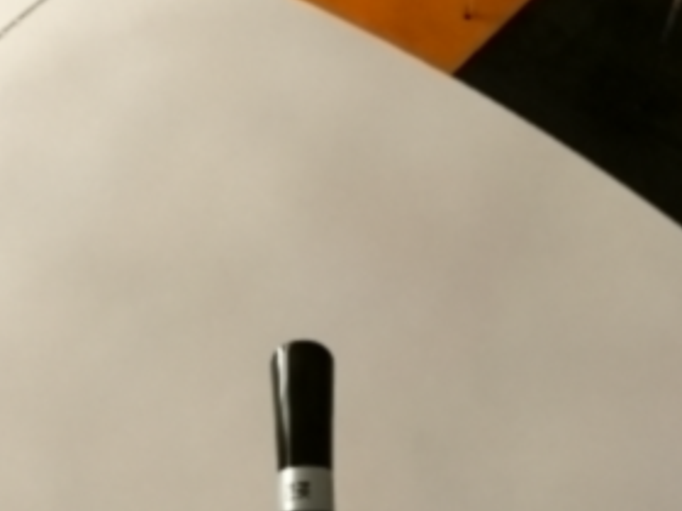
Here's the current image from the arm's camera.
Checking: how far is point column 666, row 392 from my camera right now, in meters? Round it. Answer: about 0.31m
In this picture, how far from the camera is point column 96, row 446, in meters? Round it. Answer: about 0.33m
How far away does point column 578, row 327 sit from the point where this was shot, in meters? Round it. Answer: about 0.33m
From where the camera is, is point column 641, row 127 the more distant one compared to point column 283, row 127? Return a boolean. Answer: true
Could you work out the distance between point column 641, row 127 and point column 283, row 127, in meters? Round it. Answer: about 1.16m
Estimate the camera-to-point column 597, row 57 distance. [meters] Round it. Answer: about 1.37m
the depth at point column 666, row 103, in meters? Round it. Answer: about 1.29m
